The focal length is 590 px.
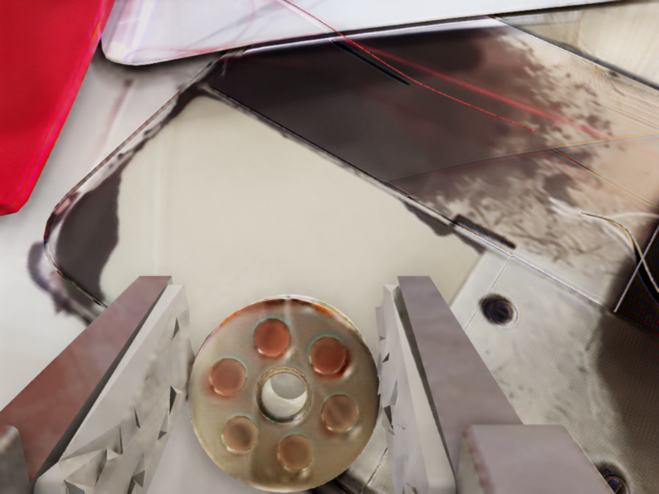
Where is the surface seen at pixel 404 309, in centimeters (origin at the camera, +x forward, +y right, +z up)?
(7.1, 0.9, -0.8)

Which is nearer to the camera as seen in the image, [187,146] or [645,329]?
[645,329]

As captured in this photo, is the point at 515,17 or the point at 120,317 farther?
the point at 515,17

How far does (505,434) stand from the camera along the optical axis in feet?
0.129

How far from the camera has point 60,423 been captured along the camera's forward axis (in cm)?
4.8

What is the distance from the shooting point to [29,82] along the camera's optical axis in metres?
0.124

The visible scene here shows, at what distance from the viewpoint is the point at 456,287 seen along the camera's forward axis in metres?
0.113

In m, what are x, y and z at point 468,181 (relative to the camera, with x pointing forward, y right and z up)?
(0.125, 0.030, 0.014)

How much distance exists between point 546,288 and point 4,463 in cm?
9.7

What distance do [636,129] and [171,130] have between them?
0.105 m

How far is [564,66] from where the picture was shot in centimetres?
14.0

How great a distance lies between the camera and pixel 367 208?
0.122 metres

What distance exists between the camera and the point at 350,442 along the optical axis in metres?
0.078

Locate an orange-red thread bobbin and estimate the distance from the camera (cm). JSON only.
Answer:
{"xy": [332, 404], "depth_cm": 7.9}

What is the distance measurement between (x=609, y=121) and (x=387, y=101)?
0.165 feet

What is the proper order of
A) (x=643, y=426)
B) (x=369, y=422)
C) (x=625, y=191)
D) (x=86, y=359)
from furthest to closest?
(x=625, y=191)
(x=643, y=426)
(x=369, y=422)
(x=86, y=359)

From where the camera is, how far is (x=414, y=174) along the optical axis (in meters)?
0.126
